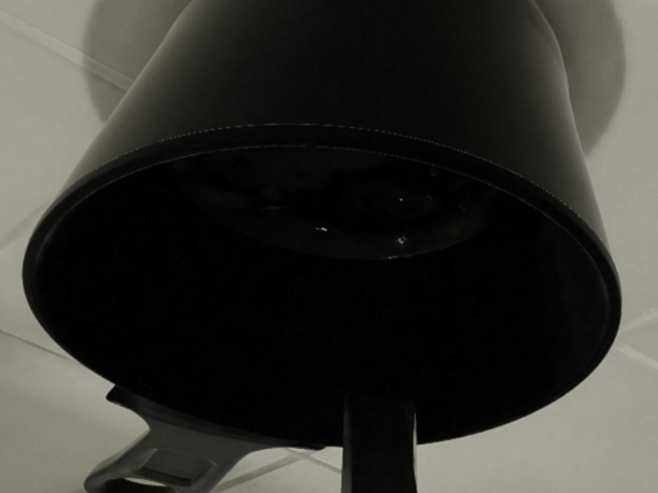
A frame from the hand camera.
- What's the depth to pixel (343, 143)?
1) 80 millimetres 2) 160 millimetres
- 2
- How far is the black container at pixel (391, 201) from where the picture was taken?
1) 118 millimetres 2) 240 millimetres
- 2
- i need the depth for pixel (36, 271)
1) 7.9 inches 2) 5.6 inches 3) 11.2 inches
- 1
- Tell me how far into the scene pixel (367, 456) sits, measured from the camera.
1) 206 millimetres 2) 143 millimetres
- 2
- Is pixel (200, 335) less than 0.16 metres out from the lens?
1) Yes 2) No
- 2
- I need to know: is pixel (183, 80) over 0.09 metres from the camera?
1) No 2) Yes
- 2
